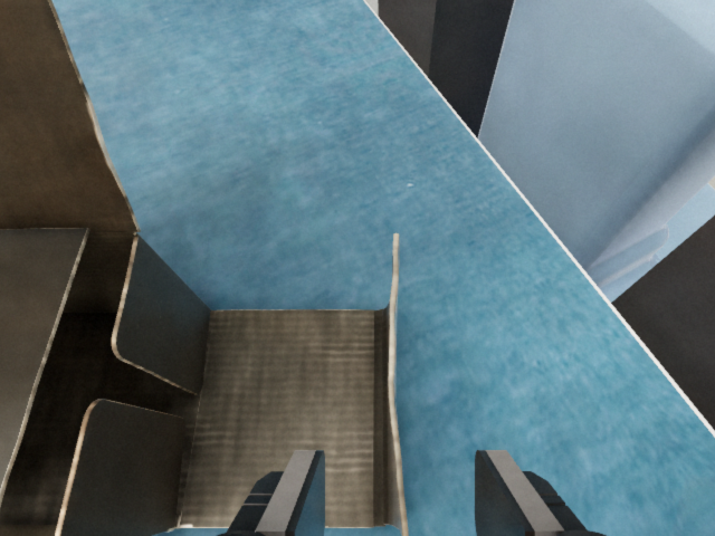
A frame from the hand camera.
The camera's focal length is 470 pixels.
<question>Could you work out the distance between the surface at 25,226 and the surface at 311,517?</question>
<answer>5.9in</answer>
<question>What's the front-to-back distance from the surface at 266,335 to the surface at 304,47, relative to the camera?</question>
<answer>3.9in</answer>
<question>How much farther into the scene does the surface at 150,46 lie than the surface at 25,226?</question>
<answer>6.9in</answer>
